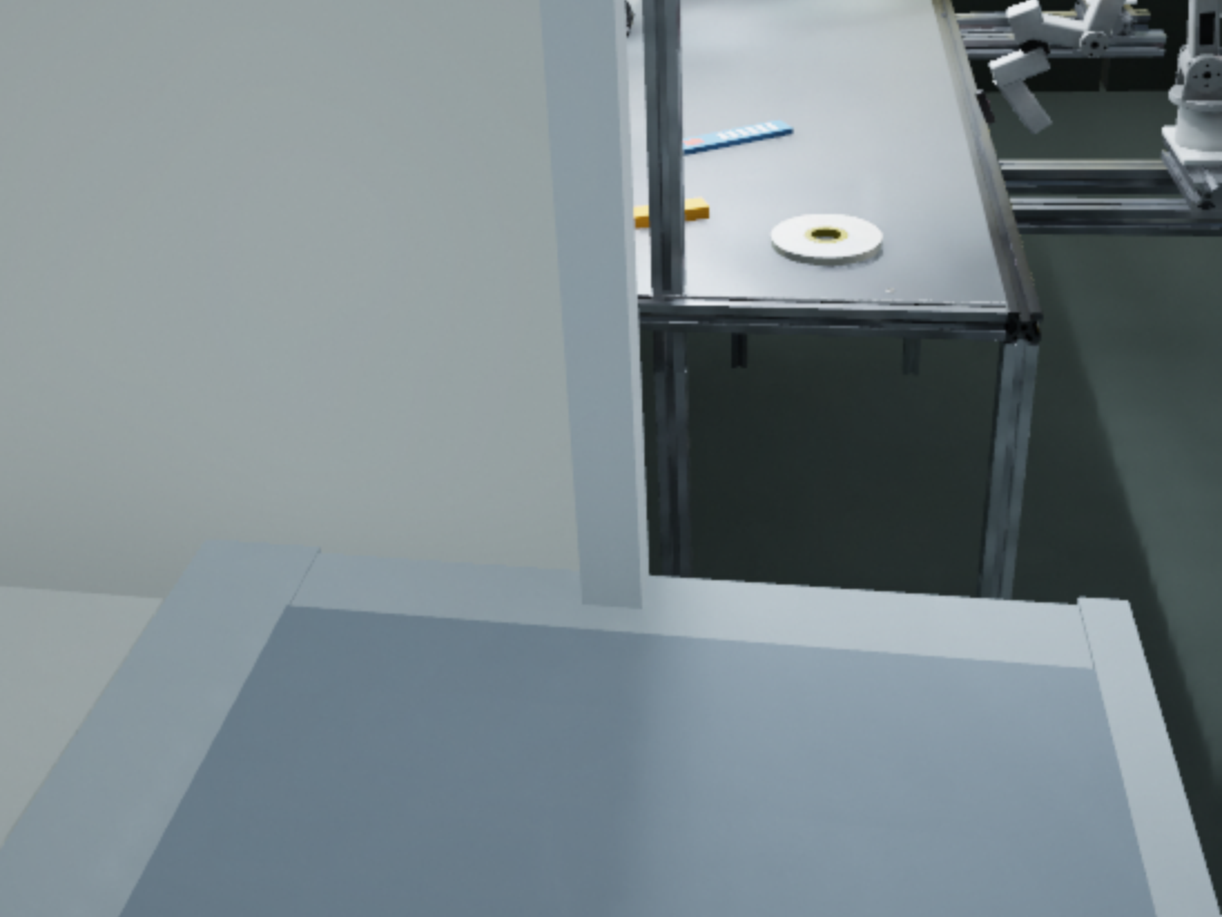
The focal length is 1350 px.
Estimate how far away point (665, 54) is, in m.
1.177
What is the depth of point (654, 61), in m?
1.181
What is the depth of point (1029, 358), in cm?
122.1
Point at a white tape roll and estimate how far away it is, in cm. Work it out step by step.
Pixel: (790, 242)
Opposite edges: (771, 239), (882, 239)
Span in pixels = 882 - 771 = 111 px
Actual span: about 10.8 cm
Depth = focal length * actual span / span in pixels = 1350 * 10.8 / 111 = 131.4 cm
